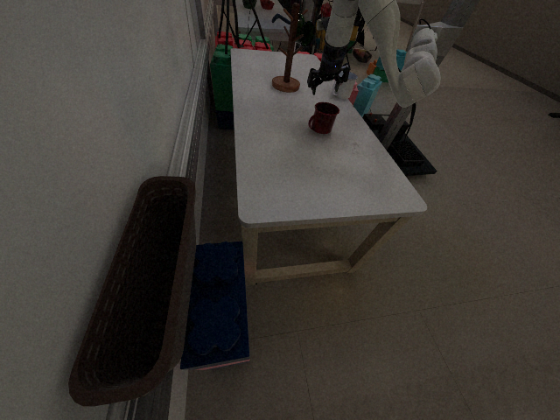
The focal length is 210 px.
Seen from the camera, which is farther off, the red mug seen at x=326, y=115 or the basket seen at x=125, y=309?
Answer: The red mug
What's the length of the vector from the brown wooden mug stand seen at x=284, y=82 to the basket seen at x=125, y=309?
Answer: 1.14 m
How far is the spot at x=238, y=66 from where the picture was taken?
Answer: 1.20 m
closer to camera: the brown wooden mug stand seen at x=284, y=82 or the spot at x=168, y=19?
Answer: The spot at x=168, y=19
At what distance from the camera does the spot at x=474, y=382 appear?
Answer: 0.84 m
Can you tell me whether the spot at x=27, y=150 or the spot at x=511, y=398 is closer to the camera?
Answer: The spot at x=27, y=150
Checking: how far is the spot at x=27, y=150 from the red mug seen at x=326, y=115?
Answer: 0.79 m
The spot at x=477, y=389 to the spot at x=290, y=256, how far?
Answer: 0.91 m
